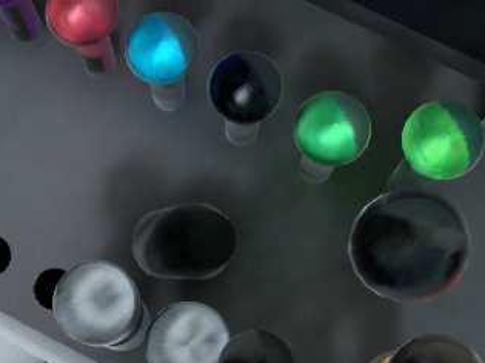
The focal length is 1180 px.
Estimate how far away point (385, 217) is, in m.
0.223
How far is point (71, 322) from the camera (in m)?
0.241
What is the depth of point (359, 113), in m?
0.259
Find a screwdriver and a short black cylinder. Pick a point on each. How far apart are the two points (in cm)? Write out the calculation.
Screwdriver: pixel (251, 100), depth ≈ 26.2 cm
Short black cylinder: pixel (190, 229), depth ≈ 28.2 cm
Offset in the image plane ≈ 3.0 cm
Depth offset = 28.2 - 26.2 = 2.0 cm
Distance = √(offset in the image plane² + depth offset²) = √(3.0² + 2.0²) = 3.6 cm
